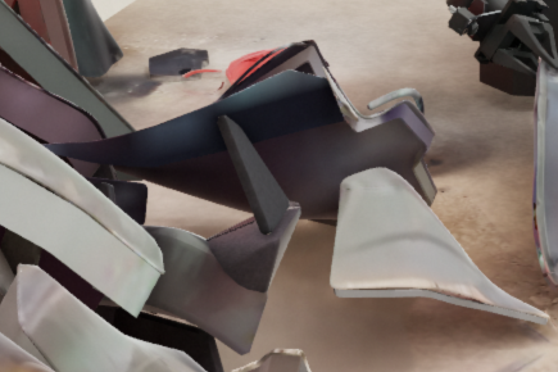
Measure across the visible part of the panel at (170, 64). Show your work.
Actual size ≈ 11.0 cm
Edges: (148, 64), (209, 64)
Size in pixels = 209 - 148 = 61 px
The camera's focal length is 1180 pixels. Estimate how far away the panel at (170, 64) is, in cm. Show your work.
Depth = focal length · actual size / size in pixels = 1180 · 11.0 / 61 = 212.8 cm
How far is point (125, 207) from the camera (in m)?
1.175
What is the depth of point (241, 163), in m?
1.174
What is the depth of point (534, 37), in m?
1.492
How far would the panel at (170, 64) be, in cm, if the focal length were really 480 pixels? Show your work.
Depth = focal length · actual size / size in pixels = 480 · 11.0 / 61 = 86.6 cm
